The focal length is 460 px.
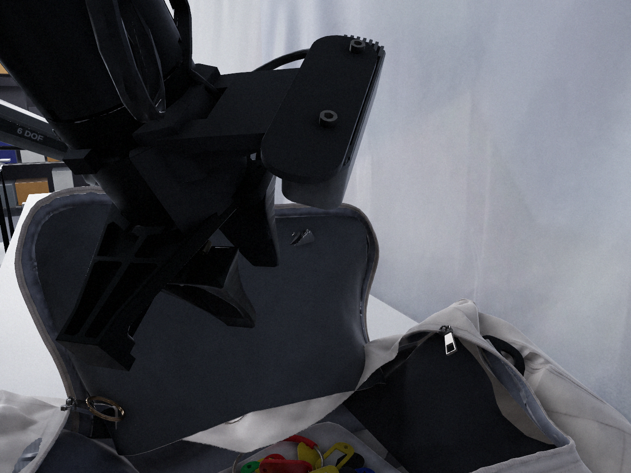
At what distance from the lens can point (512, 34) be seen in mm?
607

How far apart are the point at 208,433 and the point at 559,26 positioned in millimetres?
593

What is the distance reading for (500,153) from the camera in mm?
649

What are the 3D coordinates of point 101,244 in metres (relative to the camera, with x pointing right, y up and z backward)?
(-0.088, -0.003, -0.189)

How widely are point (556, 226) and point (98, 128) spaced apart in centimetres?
58.0

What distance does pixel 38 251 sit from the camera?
1.149 ft

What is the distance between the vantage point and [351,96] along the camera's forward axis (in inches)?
6.06

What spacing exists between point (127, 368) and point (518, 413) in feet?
1.453

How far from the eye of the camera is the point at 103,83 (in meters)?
0.143

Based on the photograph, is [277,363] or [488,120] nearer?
[277,363]

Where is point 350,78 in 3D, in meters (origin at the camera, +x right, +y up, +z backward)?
(0.012, 0.055, -0.161)

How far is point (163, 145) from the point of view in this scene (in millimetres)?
153

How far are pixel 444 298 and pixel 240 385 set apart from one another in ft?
1.689

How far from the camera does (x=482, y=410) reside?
1.207 feet

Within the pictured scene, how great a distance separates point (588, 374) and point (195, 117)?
605mm

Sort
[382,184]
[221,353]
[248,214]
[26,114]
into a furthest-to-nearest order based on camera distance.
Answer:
[382,184] > [26,114] > [221,353] > [248,214]

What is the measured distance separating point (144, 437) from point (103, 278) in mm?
205

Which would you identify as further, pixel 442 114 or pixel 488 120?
pixel 442 114

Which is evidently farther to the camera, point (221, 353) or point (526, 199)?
point (526, 199)

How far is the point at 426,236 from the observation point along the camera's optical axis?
80.9 cm

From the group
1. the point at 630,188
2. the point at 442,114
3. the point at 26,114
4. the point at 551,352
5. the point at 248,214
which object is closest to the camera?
the point at 248,214

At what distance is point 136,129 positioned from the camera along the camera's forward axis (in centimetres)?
15.6

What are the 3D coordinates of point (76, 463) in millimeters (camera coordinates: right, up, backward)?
(-151, -143, -289)
